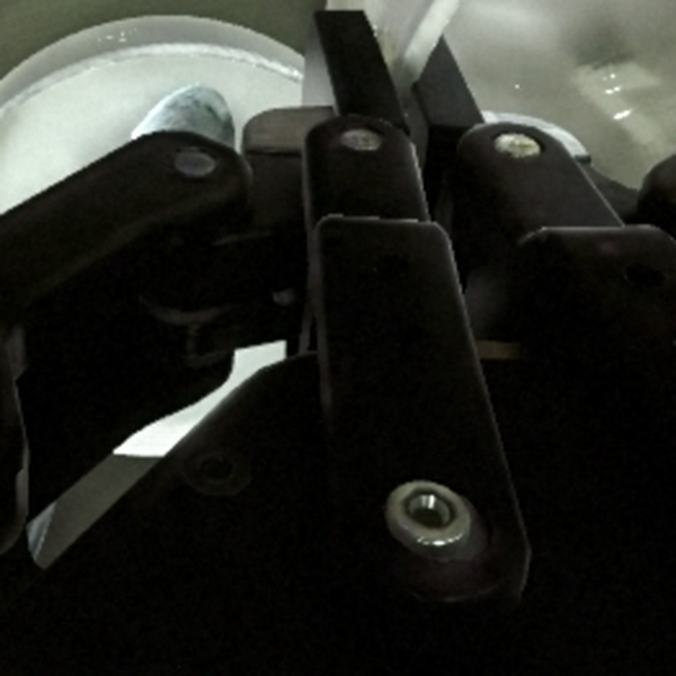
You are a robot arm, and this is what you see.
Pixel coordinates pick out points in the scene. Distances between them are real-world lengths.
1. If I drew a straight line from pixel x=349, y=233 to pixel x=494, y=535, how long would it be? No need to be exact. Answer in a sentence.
Going straight from pixel x=349, y=233 to pixel x=494, y=535 covers 0.03 metres.
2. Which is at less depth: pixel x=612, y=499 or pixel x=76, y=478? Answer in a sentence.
From the camera's viewpoint, the closer of pixel x=612, y=499 and pixel x=76, y=478 is pixel x=612, y=499.
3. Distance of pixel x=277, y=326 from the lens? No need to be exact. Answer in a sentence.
Seen from the camera, pixel x=277, y=326 lies at a depth of 0.13 metres.
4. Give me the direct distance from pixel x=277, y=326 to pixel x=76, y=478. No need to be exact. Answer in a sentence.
Measured point to point, pixel x=277, y=326 and pixel x=76, y=478 are 0.03 metres apart.
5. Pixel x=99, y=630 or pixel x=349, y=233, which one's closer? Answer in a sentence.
Measured from the camera, the closer of pixel x=349, y=233 and pixel x=99, y=630 is pixel x=99, y=630.
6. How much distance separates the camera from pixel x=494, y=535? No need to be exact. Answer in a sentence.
From the viewpoint of this photo, pixel x=494, y=535 is 0.08 metres away.
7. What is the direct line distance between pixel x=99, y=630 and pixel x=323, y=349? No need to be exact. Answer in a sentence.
The real-world distance between pixel x=99, y=630 and pixel x=323, y=349 is approximately 0.03 metres.
